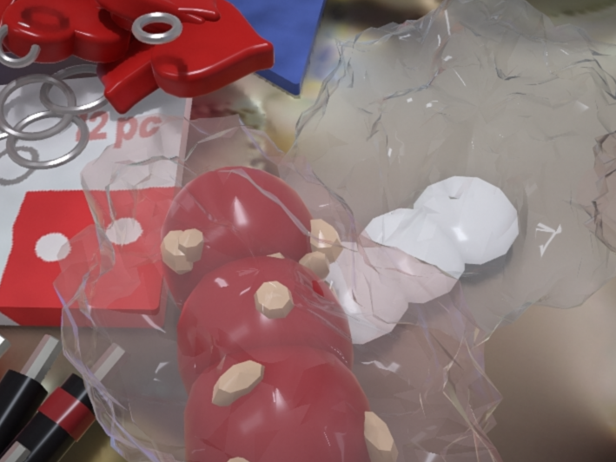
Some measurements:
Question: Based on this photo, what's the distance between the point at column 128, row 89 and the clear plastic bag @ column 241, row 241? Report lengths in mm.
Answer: 75 mm

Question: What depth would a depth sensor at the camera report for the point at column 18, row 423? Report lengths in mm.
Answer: 115 mm

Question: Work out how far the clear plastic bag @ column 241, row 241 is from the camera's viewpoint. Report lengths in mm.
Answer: 100 mm

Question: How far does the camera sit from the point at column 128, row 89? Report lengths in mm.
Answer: 160 mm

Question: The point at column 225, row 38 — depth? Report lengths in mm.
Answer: 157 mm

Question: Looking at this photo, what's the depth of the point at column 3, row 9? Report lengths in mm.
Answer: 163 mm

